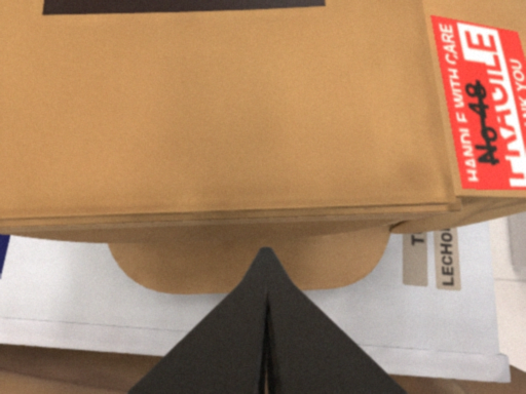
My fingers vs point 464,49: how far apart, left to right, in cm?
8.7 centimeters to the right
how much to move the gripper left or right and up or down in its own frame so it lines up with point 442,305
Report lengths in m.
0.148 meters to the right and 0.115 meters down
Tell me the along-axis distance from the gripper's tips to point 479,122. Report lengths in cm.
approx. 2.9 centimeters
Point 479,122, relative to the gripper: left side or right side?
right
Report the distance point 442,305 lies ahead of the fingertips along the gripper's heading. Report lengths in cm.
approx. 7.4 centimeters
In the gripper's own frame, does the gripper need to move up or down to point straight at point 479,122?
up
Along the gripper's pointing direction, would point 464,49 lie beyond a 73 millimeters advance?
no
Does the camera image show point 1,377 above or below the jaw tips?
below
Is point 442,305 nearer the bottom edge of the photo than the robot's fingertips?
yes
